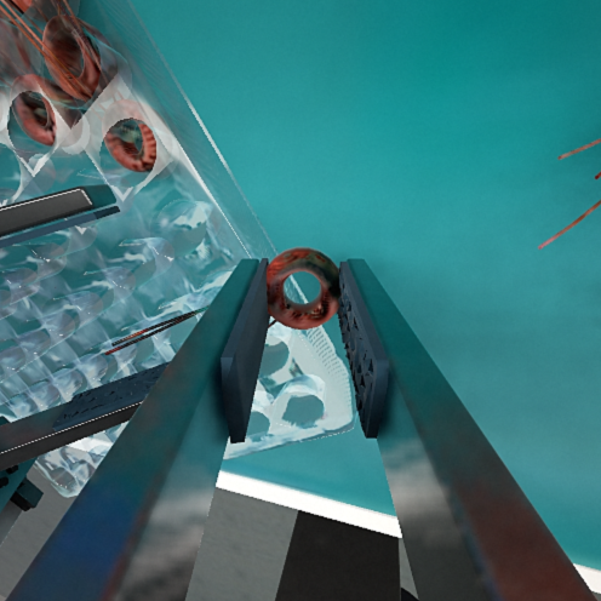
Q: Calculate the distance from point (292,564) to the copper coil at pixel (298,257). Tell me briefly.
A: Around 16.8 inches.
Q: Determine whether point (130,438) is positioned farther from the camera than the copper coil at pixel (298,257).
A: No
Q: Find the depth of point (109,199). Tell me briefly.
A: 3.7 inches from the camera.
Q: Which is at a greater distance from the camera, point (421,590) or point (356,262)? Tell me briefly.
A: Point (356,262) is deeper.
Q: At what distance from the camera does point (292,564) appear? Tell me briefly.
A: About 13.8 inches from the camera.
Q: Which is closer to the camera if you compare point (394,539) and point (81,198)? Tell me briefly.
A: Point (81,198) is in front.
